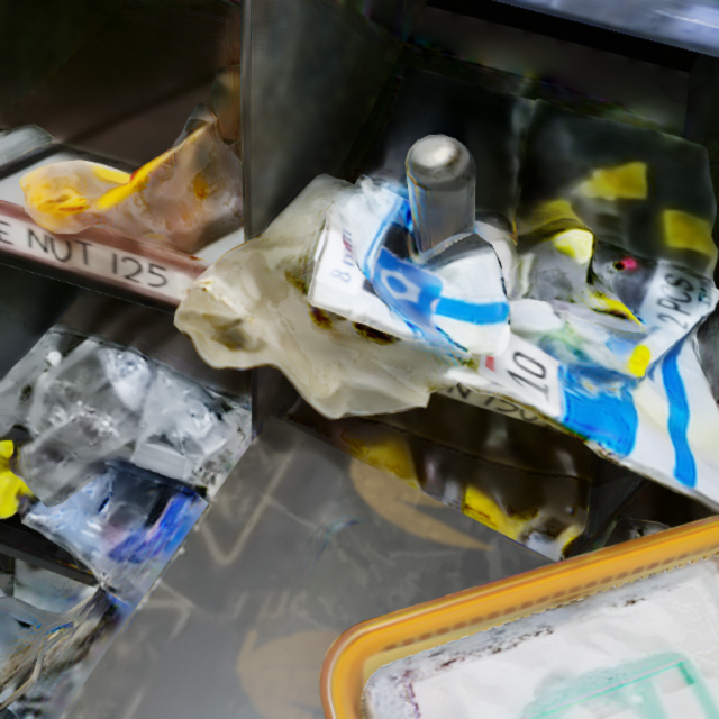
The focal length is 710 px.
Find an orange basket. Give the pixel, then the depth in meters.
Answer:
(502, 602), 0.358 meters

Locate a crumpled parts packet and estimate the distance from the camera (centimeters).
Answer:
(365, 258), 33.3 centimeters

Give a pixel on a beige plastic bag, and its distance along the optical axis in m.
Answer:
(236, 309), 0.300 m

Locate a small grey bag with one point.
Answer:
(45, 454)

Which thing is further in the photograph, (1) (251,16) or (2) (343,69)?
(2) (343,69)

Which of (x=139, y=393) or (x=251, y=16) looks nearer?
(x=251, y=16)

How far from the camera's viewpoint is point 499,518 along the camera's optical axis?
50.2cm

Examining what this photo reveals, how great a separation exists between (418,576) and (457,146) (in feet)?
0.826

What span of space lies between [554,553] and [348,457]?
155mm

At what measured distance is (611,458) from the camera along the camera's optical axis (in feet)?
0.949

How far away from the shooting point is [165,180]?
35.1 centimetres

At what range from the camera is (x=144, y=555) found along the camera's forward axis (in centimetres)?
68.5

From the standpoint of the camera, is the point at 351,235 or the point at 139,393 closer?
the point at 351,235

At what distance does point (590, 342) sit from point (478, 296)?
2.08 inches

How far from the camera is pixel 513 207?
0.380 metres

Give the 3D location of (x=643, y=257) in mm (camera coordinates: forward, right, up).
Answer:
(361, 145, 52)

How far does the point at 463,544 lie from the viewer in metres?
0.429

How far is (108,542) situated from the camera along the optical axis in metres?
0.690

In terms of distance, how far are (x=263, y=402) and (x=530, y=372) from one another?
212mm

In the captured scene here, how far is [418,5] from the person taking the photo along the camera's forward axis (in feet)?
1.925

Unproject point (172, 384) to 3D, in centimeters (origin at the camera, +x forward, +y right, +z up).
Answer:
(55.0, -14.6, -2.0)

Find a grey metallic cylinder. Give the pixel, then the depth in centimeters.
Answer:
(453, 179), 28.4 centimeters

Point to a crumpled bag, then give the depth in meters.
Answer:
[209, 183], 0.415 meters
